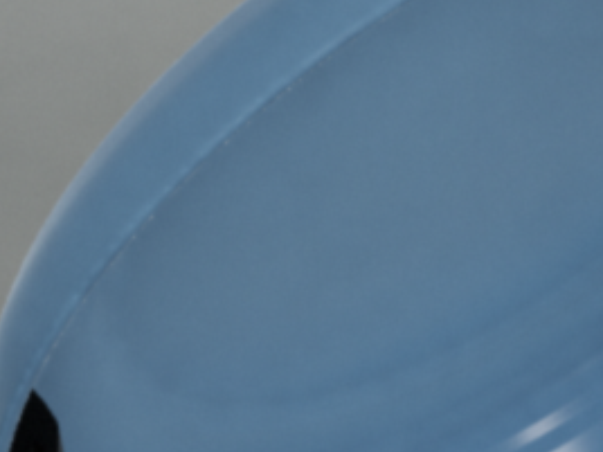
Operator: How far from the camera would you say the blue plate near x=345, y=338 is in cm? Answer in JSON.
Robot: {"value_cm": 75.2}
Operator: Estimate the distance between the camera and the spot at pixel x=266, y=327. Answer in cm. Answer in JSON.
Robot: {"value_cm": 73.5}
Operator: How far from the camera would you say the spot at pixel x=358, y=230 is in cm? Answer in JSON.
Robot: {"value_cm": 72.5}
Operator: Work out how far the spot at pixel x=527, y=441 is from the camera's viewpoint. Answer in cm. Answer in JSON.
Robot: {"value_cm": 79.5}
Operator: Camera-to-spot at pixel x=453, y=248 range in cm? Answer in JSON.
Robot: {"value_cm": 74.7}
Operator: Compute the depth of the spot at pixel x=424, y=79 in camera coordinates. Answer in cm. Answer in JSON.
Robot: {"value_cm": 69.7}
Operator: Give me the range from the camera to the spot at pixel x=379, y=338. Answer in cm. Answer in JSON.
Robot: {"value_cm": 75.9}
